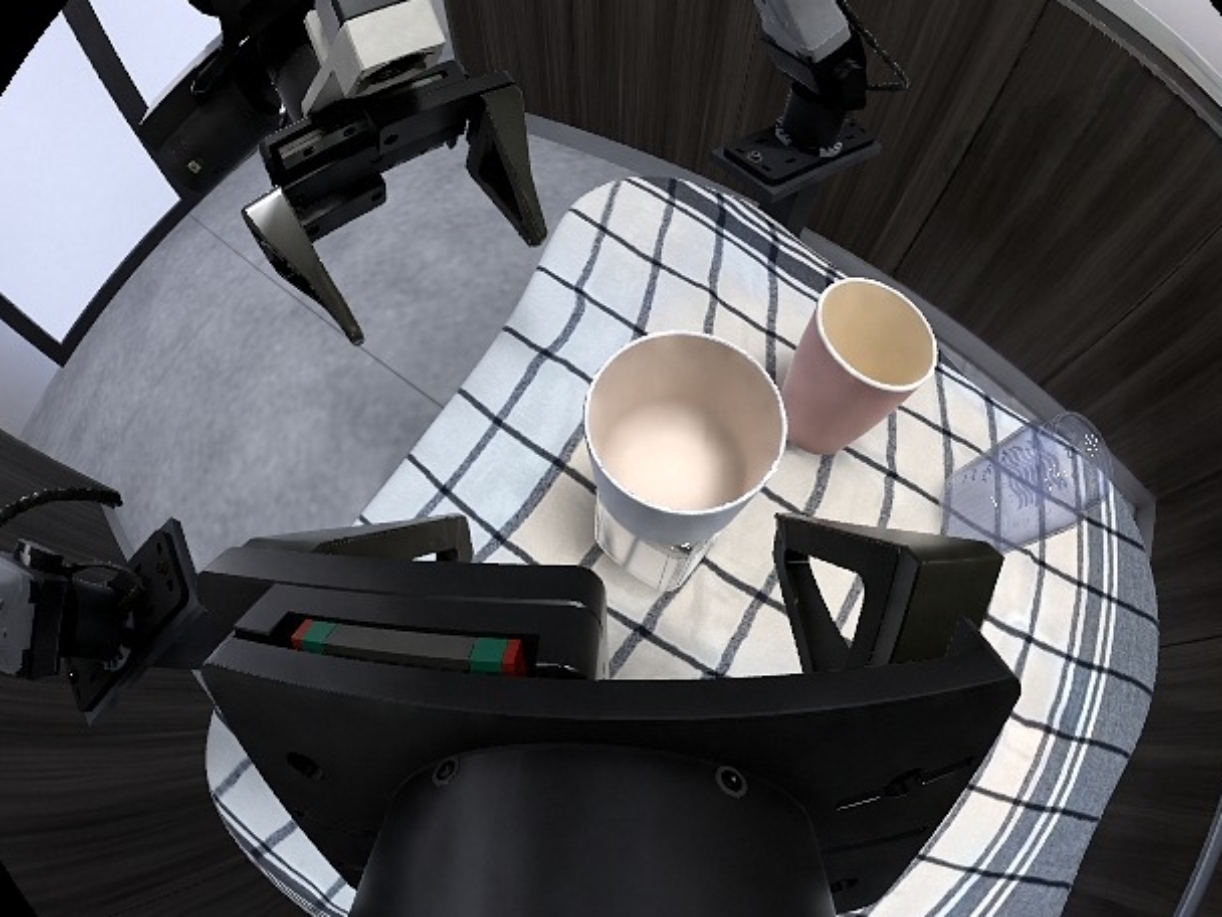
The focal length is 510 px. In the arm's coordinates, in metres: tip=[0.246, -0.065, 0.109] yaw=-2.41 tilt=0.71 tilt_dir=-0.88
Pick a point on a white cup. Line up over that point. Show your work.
White cup: pixel (642, 417)
Going straight down, the gripper lands at: (620, 595)
Error right in the image ≈ 0.009 m
Error up in the image ≈ 0.068 m
Image right, in the arm's axes = (cos(yaw), sin(yaw)) = (cos(-2.41), sin(-2.41)) = (-0.744, -0.668)
Image up, in the arm's axes = (-sin(yaw), cos(yaw)) = (0.668, -0.744)
Move = error right × image right + error up × image up = 0.009 × (-0.744, -0.668) + 0.068 × (0.668, -0.744) = (0.039, -0.057) m
Goal = tip + move = (0.246, -0.065) + (0.039, -0.057) = (0.285, -0.122) m
Length of the move = √(0.039² + (-0.057)²) = 0.069 m
Already lined up (within 0.02 m)? 0.069 ≥ 0.02, so no
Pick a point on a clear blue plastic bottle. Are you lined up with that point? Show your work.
Clear blue plastic bottle: pixel (1048, 463)
Going straight down, the gripper lands at: (620, 595)
Error right in the image ≈ 0.228 m
Error up in the image ≈ 0.045 m
Image right, in the arm's axes = (cos(yaw), sin(yaw)) = (cos(-2.41), sin(-2.41)) = (-0.744, -0.668)
Image up, in the arm's axes = (-sin(yaw), cos(yaw)) = (0.668, -0.744)
Move = error right × image right + error up × image up = 0.228 × (-0.744, -0.668) + 0.045 × (0.668, -0.744) = (-0.140, -0.186) m
Goal = tip + move = (0.246, -0.065) + (-0.140, -0.186) = (0.106, -0.251) m
Length of the move = √((-0.140)² + (-0.186)²) = 0.233 m
Lined up (within 0.02 m)? 0.233 ≥ 0.02, so no
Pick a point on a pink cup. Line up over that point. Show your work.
Pink cup: pixel (821, 425)
Going straight down, the gripper lands at: (620, 595)
Error right in the image ≈ 0.118 m
Error up in the image ≈ 0.092 m
Image right, in the arm's axes = (cos(yaw), sin(yaw)) = (cos(-2.41), sin(-2.41)) = (-0.744, -0.668)
Image up, in the arm's axes = (-sin(yaw), cos(yaw)) = (0.668, -0.744)
Move = error right × image right + error up × image up = 0.118 × (-0.744, -0.668) + 0.092 × (0.668, -0.744) = (-0.026, -0.147) m
Goal = tip + move = (0.246, -0.065) + (-0.026, -0.147) = (0.220, -0.212) m
Length of the move = √((-0.026)² + (-0.147)²) = 0.149 m
Already lined up (within 0.02 m)? 0.149 ≥ 0.02, so no
